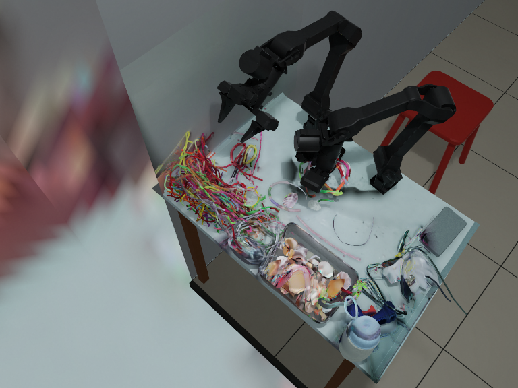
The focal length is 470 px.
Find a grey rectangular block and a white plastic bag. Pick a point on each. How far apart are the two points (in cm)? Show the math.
Grey rectangular block: pixel (442, 228), depth ≈ 137.8 cm
White plastic bag: pixel (415, 265), depth ≈ 131.2 cm
Offset across the image ≈ 14.3 cm
Depth offset = 137.8 - 131.2 = 6.6 cm
Total distance = √(offset across the image² + depth offset²) = √(14.3² + 6.6²) = 15.7 cm
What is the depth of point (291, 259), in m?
1.34
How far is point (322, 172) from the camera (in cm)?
133.1
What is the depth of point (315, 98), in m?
1.45
